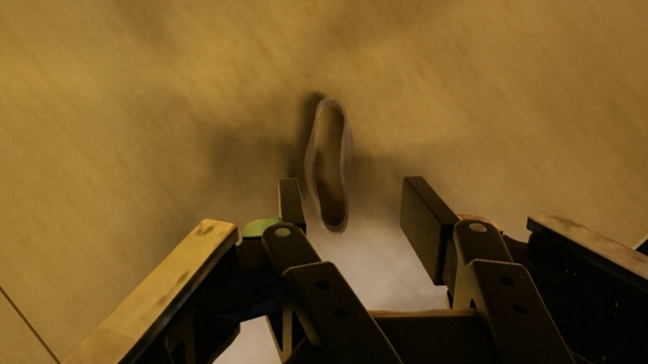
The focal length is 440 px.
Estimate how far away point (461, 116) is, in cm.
18.6
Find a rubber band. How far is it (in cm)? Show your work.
Position in the image: (310, 154)
Edge pixels: (324, 230), (333, 97)
Span in pixels = sqrt((333 - 324)^2 + (230 - 97)^2) = 133 px
Physical span ≈ 5.2 cm
Distance from the camera = focal length * physical span / span in pixels = 440 * 5.2 / 133 = 17.2 cm
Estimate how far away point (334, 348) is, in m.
0.075
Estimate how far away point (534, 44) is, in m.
0.188
